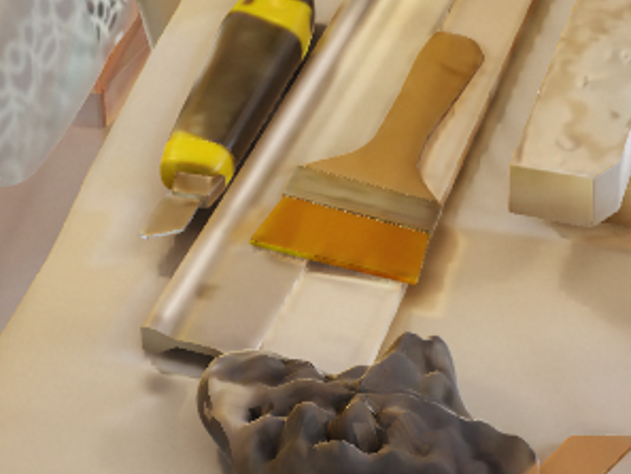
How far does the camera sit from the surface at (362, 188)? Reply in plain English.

In camera coordinates, the surface at (362, 188) has a depth of 2.19 metres.

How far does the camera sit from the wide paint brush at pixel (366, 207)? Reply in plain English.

In camera coordinates, the wide paint brush at pixel (366, 207) has a depth of 2.18 metres.

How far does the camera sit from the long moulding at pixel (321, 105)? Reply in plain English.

In camera coordinates, the long moulding at pixel (321, 105) has a depth of 2.24 metres.

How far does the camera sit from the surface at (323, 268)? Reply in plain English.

In camera coordinates, the surface at (323, 268) has a depth of 2.16 metres.

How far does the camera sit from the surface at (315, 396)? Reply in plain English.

In camera coordinates, the surface at (315, 396) has a depth of 2.04 metres.

